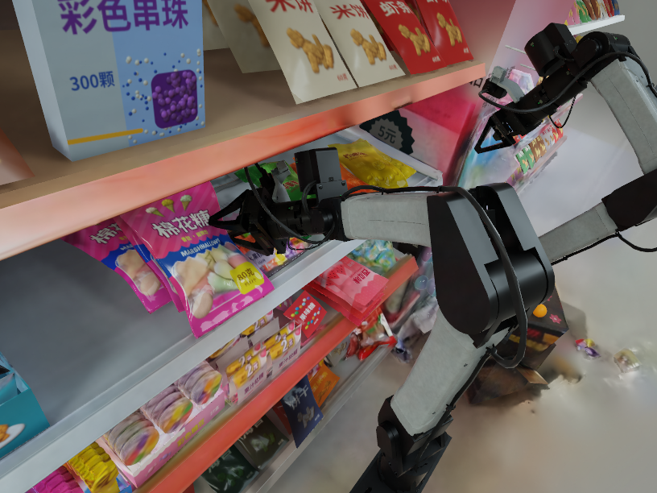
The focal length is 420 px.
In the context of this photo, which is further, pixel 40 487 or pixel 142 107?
pixel 40 487

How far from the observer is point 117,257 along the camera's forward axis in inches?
24.92

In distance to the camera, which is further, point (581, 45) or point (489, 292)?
point (581, 45)

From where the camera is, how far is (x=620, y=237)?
66.0 centimetres

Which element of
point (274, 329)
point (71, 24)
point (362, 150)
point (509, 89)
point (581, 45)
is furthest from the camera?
point (362, 150)

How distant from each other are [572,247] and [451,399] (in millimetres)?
443

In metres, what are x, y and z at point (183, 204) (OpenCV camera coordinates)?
(-0.231, -0.067, 0.684)

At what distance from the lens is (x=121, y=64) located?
365 mm

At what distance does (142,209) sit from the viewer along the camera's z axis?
25.37 inches

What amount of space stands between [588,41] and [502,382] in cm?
116.4

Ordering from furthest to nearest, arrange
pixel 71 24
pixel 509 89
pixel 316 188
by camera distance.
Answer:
1. pixel 509 89
2. pixel 316 188
3. pixel 71 24

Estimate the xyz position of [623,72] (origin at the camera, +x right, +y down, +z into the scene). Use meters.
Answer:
(0.449, -0.264, 0.600)

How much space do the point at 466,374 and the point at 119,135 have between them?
41.0 cm

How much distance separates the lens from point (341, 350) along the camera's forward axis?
4.484ft

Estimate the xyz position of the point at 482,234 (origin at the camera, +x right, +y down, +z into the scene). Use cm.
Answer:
(13.3, -1.1, 34.8)

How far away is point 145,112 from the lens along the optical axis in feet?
1.32

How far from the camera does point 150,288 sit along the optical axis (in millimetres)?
621

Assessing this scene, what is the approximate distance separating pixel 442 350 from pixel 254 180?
0.54 m

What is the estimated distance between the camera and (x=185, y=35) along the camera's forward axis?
0.39 metres

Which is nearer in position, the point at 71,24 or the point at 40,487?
the point at 71,24

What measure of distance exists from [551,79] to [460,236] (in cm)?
53.9

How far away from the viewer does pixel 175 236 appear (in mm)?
629

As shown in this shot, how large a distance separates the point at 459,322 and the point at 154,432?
1.799 ft
